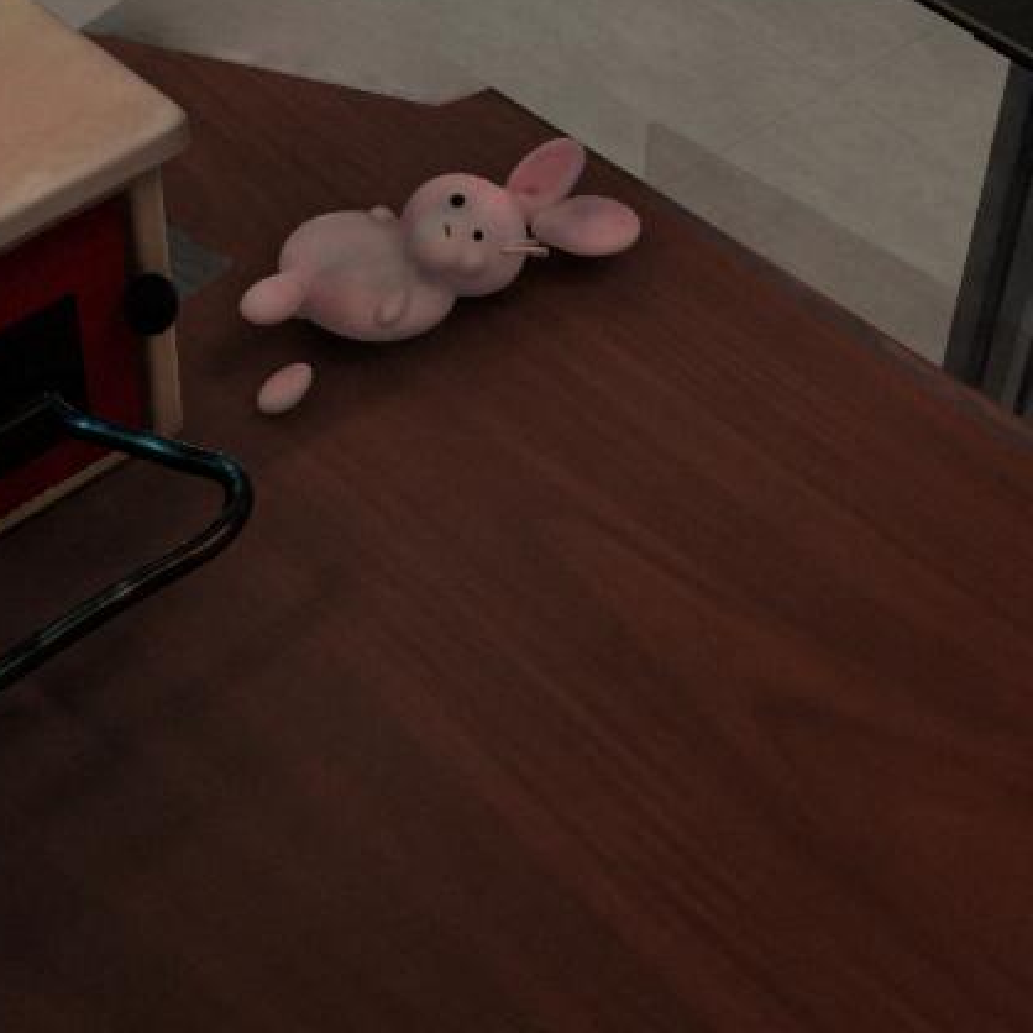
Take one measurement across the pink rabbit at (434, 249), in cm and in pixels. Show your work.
True span ≈ 3.2 cm
Edge pixels: (415, 190), (452, 303)
Span in the image = √((452 - 415)² + (303 - 190)²) = 119 px
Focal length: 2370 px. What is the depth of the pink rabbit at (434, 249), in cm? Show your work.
Depth = focal length · true span / span in the image = 2370 · 3.2 / 119 = 63.7 cm
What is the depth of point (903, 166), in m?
1.87
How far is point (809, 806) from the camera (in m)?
0.53
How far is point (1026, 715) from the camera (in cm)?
54.8
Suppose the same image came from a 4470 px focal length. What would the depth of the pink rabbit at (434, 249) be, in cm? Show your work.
Depth = focal length · true span / span in the image = 4470 · 3.2 / 119 = 120.2 cm
